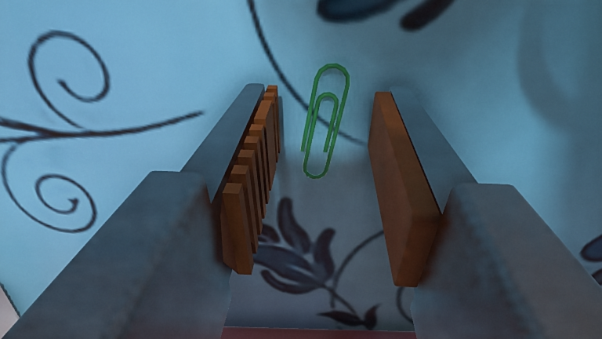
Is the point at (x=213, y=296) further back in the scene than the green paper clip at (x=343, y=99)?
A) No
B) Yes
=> A
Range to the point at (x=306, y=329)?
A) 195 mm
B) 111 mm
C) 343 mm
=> B
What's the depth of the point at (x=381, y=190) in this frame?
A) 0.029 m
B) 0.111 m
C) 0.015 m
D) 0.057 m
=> D
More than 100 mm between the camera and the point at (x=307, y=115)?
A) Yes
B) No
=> B
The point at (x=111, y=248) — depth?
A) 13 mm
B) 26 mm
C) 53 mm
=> B
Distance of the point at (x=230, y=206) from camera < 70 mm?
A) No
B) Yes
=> B
